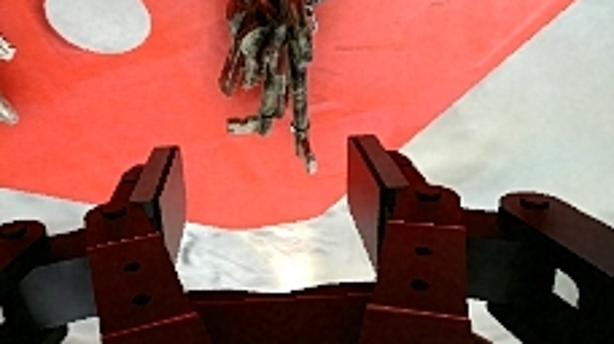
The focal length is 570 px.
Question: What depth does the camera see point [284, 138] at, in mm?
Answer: 246 mm

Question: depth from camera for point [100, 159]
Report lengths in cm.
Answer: 25.4 cm

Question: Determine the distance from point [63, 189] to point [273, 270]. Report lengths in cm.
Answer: 134.2 cm

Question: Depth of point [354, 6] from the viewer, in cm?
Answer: 18.4 cm

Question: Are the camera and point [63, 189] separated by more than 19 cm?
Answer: Yes

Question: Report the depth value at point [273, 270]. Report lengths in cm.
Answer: 159.2 cm

